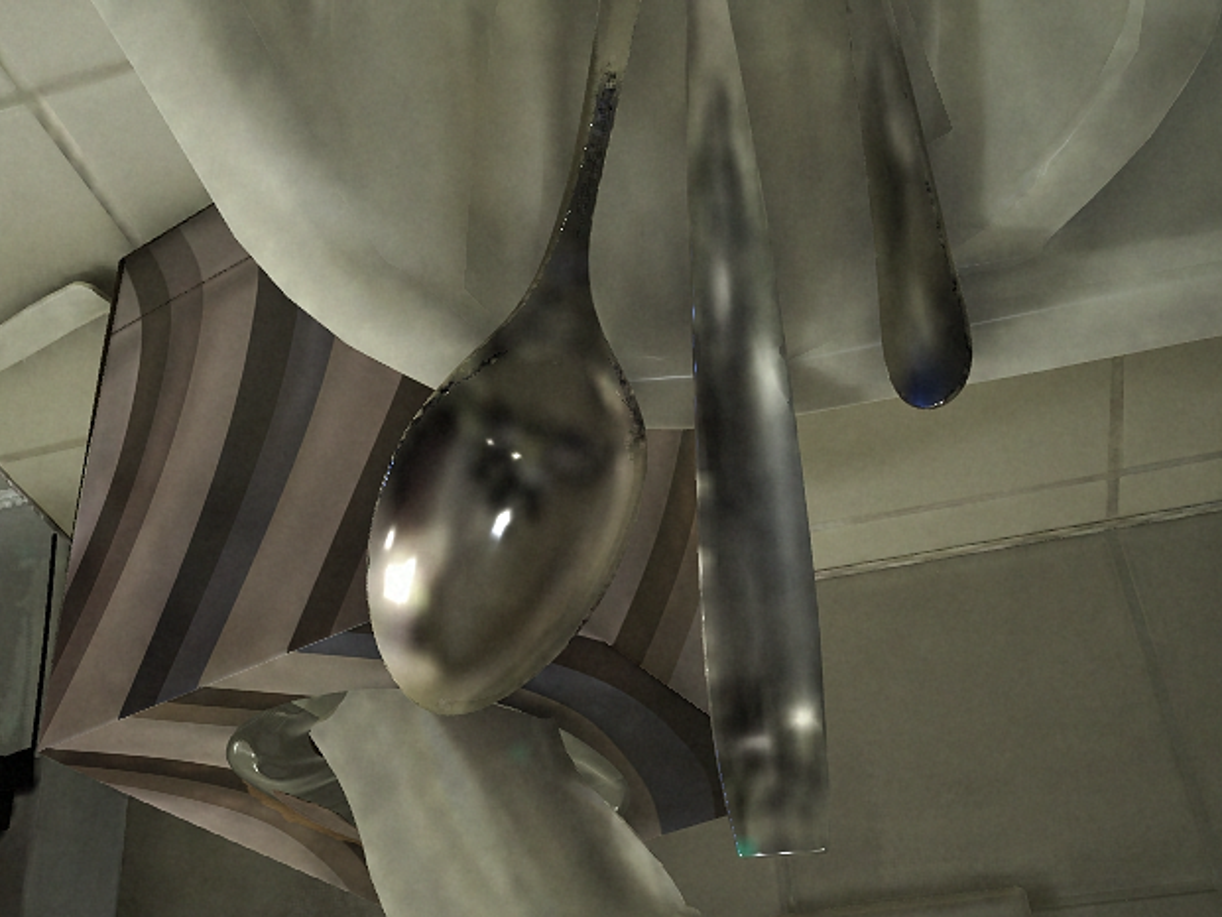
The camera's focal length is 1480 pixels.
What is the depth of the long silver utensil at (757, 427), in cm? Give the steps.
Actual size ≈ 1.4 cm
Opposite edges: (694, 432), (796, 424)
Size in the image = √((796 - 694)² + (432 - 424)²) = 102 px
Distance from the camera = focal length · actual size / size in the image = 1480 · 1.4 / 102 = 20.3 cm
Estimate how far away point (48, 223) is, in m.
0.35
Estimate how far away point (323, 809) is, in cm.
29.3
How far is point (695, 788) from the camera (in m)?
0.30
